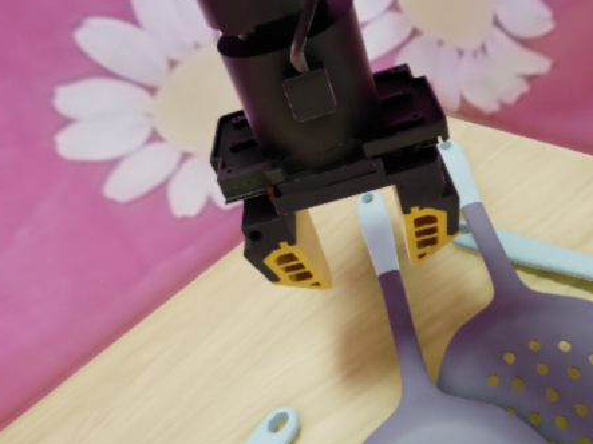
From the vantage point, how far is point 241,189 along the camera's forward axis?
23.0cm

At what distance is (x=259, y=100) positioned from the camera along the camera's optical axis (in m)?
0.209

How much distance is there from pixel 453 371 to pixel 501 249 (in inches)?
3.60

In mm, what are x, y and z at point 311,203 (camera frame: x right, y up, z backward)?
(6, 8, -227)

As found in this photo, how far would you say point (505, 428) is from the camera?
234mm

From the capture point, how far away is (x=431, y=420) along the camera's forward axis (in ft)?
0.802

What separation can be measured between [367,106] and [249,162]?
57 mm

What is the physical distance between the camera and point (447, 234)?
261 mm

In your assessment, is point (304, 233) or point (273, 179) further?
point (304, 233)

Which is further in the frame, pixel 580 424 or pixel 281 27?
pixel 580 424

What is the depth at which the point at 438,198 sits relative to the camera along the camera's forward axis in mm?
230

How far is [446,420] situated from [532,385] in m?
0.044

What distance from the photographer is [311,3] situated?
15.0cm

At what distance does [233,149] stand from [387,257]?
6.50 inches

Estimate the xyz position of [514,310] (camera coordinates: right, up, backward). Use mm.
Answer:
(108, -44, -267)

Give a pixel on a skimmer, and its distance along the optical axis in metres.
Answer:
(412, 428), 0.245 metres

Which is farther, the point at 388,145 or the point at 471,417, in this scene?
the point at 471,417

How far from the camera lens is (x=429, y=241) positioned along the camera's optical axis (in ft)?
0.895
